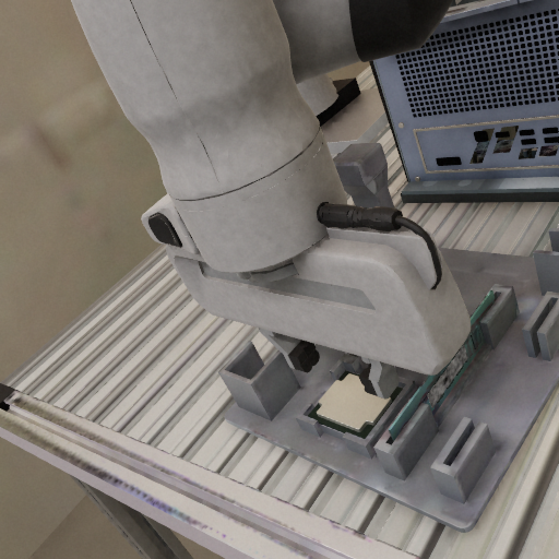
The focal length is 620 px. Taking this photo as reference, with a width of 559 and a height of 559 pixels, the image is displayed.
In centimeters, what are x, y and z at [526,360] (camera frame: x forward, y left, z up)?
(40.9, -16.4, -5.4)

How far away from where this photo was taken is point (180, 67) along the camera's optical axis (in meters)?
0.261

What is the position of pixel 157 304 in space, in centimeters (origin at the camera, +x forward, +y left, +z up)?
(69.2, 13.6, -2.8)

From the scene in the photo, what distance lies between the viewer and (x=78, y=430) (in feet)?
1.811

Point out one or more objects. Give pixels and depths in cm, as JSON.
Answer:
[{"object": "memory module", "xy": [436, 395], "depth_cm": 39.3}]

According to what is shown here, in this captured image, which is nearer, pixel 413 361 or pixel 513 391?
pixel 413 361

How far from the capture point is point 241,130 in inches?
11.09

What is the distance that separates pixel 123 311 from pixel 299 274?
42.4 cm

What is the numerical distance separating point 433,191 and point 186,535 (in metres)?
0.393

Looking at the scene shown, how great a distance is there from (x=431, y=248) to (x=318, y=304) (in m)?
0.082

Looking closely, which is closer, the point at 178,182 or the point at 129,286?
the point at 178,182

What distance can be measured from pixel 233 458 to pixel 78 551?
4.406 ft

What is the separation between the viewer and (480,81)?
537 mm

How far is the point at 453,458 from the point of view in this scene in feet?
1.143

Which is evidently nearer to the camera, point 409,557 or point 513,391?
point 409,557

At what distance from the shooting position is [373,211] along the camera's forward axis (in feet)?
0.940

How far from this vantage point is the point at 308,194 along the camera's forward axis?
305mm

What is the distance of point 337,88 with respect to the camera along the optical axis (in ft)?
3.001
